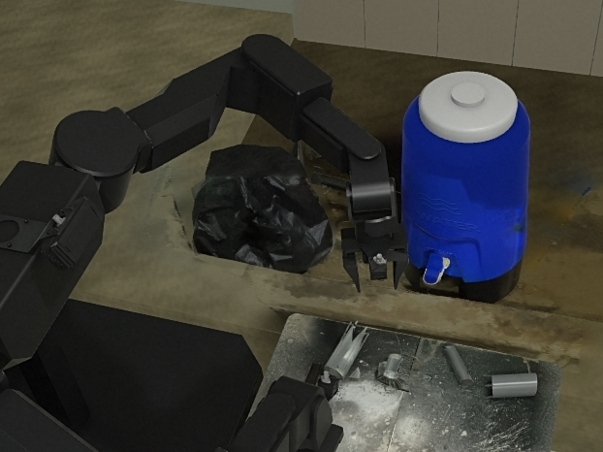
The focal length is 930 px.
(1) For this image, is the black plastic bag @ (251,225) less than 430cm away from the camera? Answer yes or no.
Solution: yes
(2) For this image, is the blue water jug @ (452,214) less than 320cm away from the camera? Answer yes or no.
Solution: yes
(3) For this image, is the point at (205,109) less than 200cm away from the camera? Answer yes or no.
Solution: yes
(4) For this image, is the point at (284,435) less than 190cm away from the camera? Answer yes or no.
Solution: yes
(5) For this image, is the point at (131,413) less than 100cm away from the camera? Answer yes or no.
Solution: no
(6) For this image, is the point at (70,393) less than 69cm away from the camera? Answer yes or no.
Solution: no
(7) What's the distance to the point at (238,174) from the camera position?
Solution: about 180cm
